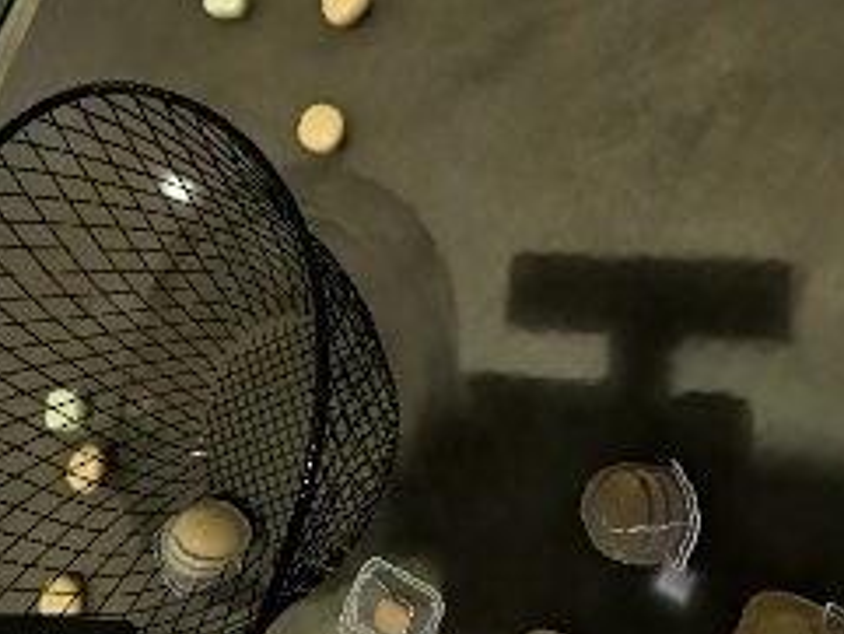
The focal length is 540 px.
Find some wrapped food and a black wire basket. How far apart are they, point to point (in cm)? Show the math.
Wrapped food: at (187, 555), depth ≈ 21.9 cm
Black wire basket: at (313, 264), depth ≈ 12.7 cm
Gap in the image plane ≈ 12.7 cm
Depth gap = 21.9 − 12.7 = 9.2 cm
Straight-line distance = √(gap in the image plane² + depth gap²) = √(12.7² + 9.2²) = 15.7 cm
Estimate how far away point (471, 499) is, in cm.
22.1
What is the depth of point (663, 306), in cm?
20.8
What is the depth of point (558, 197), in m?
0.23
